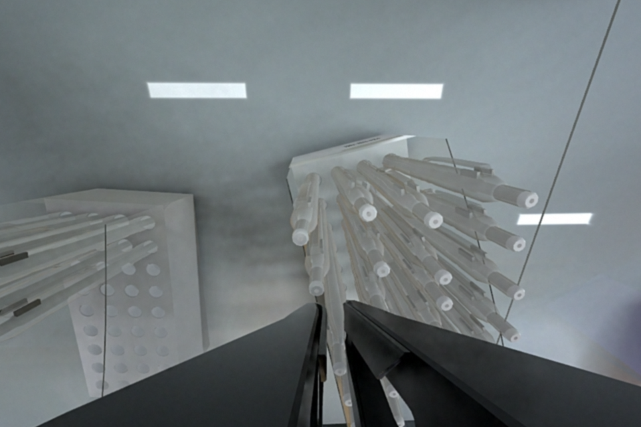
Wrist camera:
Tell me the end-effector-frame translation to point (103, 86).
left by 6.2 inches, up by 4.9 inches and forward by 3.7 inches
If the gripper moves 8 inches in the direction it points, is it still short of point (28, 119), or not?
no
Please give the horizontal and the vertical move that line up the jaws with point (46, 186).
left by 8.9 inches and up by 2.1 inches
Which way should the end effector shift to line up with point (28, 119), left or right?
left
How far must you still advance to be level with point (46, 186)?
4.3 inches
camera image wise should i go up or down to be aiming at point (28, 119)
up
